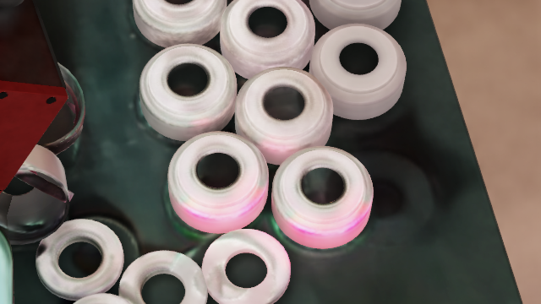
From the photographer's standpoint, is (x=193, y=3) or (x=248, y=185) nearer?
(x=248, y=185)

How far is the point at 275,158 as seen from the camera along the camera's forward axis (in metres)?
1.029

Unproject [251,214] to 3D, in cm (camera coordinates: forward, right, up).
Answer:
(100.5, -1.3, -4.2)

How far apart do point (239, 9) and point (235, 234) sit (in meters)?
0.169

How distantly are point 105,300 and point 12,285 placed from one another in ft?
0.289

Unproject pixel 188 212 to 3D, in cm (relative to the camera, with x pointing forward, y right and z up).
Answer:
(99.6, -5.5, -4.0)

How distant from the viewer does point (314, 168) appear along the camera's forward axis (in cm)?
100.5

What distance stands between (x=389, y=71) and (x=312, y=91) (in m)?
0.057

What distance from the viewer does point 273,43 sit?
105.2 cm

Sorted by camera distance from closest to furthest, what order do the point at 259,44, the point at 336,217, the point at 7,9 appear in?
the point at 7,9
the point at 336,217
the point at 259,44

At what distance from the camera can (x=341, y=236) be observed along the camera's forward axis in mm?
995

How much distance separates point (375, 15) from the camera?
1.073m

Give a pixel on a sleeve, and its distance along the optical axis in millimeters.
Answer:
(221,109), 1031 millimeters

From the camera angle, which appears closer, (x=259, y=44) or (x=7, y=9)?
(x=7, y=9)

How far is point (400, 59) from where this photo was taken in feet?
3.455

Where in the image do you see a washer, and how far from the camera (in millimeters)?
[65,283], 982 millimeters

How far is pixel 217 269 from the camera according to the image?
3.247ft

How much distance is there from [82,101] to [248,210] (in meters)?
0.135

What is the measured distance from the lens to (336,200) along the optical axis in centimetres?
99.2
